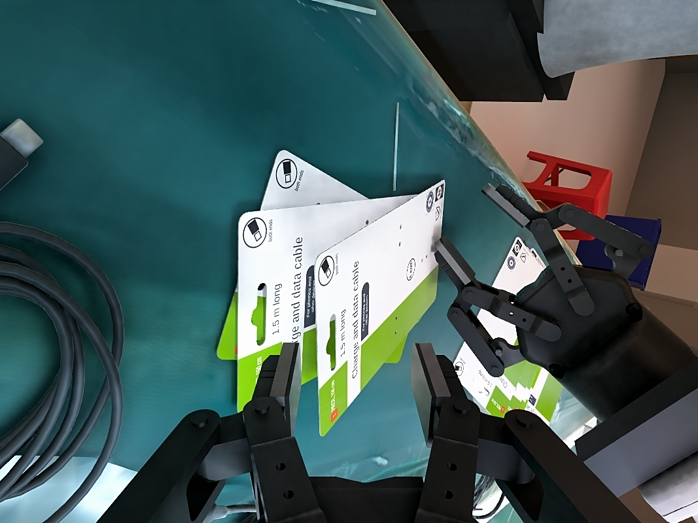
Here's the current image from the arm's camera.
Query: Work out how far the fanned card at (367,289) is from the camera's viewpoint. [centimeters]
Result: 25 cm.
Query: Work out how far the coiled dark grey cable at (23,281) is from the camera's viewpoint. [centimeters]
Result: 13 cm.
Query: Work out how far the green white card at (514,405) is from the camera's viewpoint. [centimeters]
Result: 50 cm.
